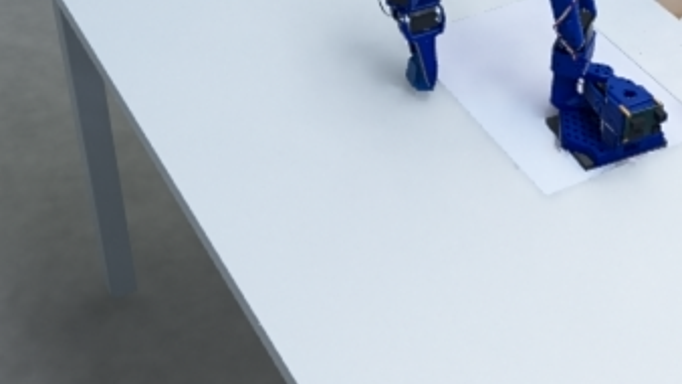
Depth comparison of pixel column 271, row 370 and pixel column 319, row 53: the farther is pixel column 271, row 370.
Depth comparison of pixel column 594, row 364 and pixel column 83, row 138: the farther is pixel column 83, row 138.
Depth comparison of pixel column 586, row 330 and pixel column 204, row 106: the farther is pixel column 204, row 106.
The z-distance from the camera to pixel column 214, row 233 is 1.20 m.
The direct distance between pixel column 319, row 53 and pixel column 214, row 233 works out to 0.30 m.
